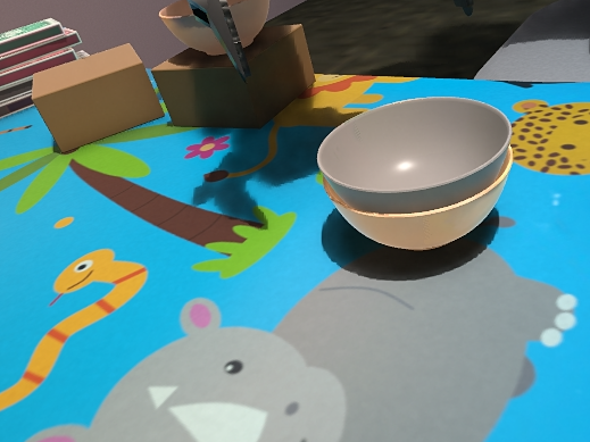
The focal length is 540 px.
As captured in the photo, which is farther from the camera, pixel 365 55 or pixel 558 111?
pixel 365 55

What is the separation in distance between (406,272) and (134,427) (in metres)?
0.116

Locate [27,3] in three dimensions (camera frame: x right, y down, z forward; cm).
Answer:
(-82.4, -67.5, 178.7)

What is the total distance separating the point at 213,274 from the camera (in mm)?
254

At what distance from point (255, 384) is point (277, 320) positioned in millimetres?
31

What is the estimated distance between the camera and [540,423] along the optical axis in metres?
0.150

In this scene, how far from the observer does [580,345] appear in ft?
0.549

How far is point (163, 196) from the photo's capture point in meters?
0.333

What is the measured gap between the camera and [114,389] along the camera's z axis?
0.210 m

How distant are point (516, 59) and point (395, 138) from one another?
0.692 metres

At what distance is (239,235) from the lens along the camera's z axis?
0.275 m

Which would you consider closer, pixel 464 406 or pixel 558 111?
pixel 464 406

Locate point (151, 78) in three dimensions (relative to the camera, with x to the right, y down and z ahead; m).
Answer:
(-0.141, -0.141, 0.557)

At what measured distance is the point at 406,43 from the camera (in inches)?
72.34

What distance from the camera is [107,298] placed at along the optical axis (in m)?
0.260

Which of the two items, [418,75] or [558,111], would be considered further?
[418,75]

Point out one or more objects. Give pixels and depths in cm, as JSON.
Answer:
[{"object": "brown box", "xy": [100, 83], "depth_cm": 42.1}]

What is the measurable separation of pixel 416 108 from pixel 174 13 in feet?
0.766
